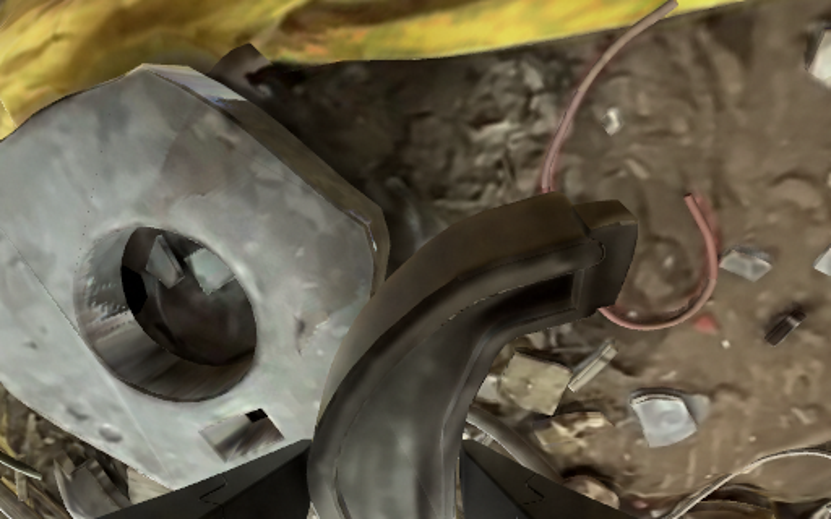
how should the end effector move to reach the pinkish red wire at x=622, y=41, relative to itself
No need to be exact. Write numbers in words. three inches right, five inches up and two inches forward
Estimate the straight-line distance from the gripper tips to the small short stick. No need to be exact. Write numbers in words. four inches
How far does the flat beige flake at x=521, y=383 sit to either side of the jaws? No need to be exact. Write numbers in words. two inches right
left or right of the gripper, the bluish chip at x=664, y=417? right
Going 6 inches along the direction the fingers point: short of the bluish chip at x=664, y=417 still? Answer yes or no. no
